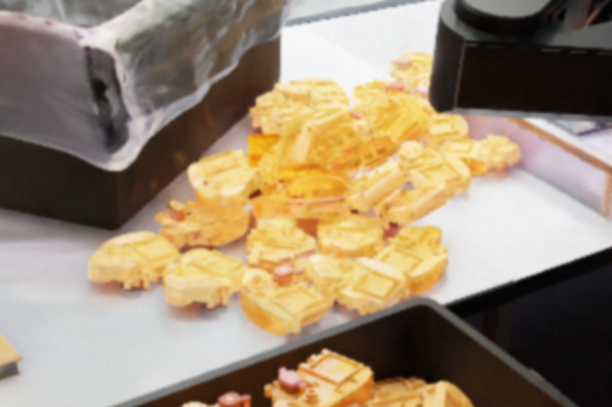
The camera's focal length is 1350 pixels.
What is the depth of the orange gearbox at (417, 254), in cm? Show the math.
True span ≈ 7.5 cm
Endpoints: (395, 234), (442, 276)
Apparent span = √((442 - 395)² + (276 - 234)²) = 63 px
Distance = focal length × true span / apparent span = 1350 × 7.5 / 63 = 160.7 cm
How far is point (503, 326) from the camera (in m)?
2.201
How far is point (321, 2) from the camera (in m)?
2.266
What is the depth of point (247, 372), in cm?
129.6
